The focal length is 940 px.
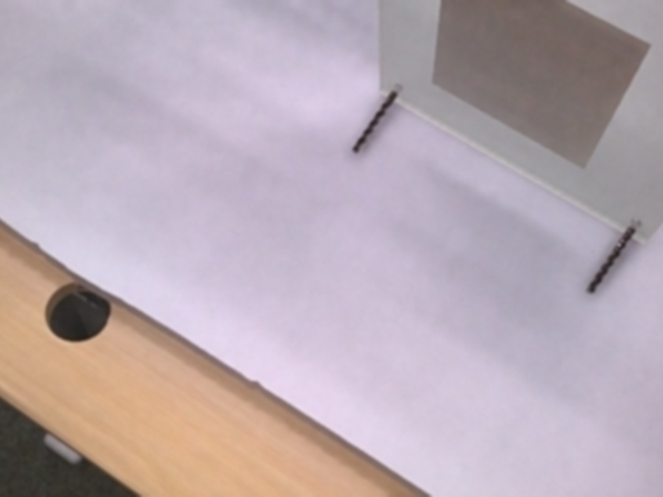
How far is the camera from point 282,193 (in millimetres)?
732

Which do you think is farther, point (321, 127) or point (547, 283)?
point (321, 127)

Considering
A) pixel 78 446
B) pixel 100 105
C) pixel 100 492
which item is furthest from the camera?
pixel 100 492

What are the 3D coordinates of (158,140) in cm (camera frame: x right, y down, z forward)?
(-13.9, -8.7, 74.8)

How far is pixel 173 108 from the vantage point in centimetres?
76.2

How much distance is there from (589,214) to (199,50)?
346 millimetres

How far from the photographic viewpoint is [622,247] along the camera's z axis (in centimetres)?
71.1

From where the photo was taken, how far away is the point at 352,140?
0.757m

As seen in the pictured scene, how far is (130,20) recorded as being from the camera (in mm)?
801

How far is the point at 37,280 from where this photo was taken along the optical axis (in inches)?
27.95

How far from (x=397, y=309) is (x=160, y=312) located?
0.569 feet

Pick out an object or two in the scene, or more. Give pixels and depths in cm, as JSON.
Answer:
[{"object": "dark thin rod", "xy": [365, 138], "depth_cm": 74.9}]

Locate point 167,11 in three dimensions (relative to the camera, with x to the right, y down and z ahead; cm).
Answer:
(-14.2, -20.5, 80.7)

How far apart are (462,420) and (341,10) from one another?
14.68 inches

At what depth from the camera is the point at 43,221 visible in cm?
70.7

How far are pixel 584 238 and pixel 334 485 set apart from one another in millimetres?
269

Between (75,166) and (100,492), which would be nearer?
(75,166)

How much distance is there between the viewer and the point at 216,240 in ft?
2.330
